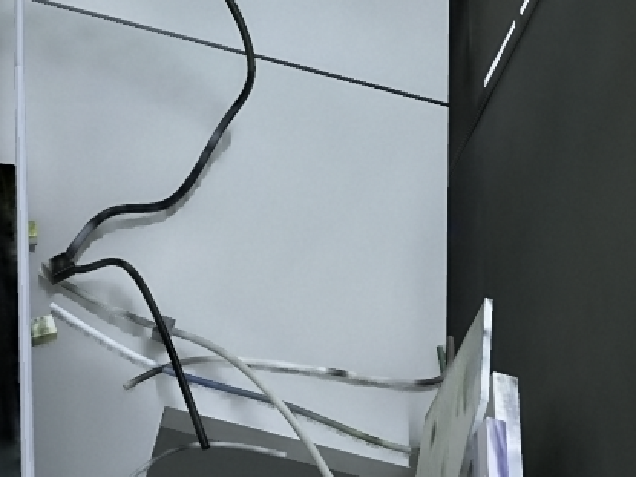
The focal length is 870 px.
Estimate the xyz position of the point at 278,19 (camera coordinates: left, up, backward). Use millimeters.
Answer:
(38, 206, -814)

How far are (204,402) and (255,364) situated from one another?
0.139 feet

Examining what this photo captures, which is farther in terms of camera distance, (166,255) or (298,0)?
(298,0)

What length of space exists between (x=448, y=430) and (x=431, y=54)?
44.8cm

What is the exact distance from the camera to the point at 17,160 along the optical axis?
0.47 m

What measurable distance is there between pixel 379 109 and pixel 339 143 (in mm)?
65

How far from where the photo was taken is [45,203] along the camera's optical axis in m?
0.60

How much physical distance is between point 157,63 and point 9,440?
0.38 m

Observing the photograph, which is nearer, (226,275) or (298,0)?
(226,275)

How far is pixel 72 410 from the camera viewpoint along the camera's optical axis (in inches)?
19.63

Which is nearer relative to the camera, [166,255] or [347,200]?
[166,255]

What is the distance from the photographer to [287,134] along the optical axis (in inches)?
27.90

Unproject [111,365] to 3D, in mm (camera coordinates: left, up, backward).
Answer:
(127, -78, -525)

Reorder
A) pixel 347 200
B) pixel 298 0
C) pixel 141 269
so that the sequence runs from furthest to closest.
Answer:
pixel 298 0
pixel 347 200
pixel 141 269

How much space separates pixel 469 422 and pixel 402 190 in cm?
27.5

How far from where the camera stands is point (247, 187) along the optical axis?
65.6cm

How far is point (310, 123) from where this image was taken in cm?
72.5

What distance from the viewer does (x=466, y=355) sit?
489mm

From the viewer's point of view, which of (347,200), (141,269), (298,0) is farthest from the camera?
(298,0)

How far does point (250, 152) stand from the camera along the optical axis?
683 millimetres

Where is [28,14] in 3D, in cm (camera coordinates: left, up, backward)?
(25.0, 19.4, -73.0)

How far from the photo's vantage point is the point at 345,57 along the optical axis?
0.80 meters

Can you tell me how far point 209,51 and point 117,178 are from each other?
0.600 ft
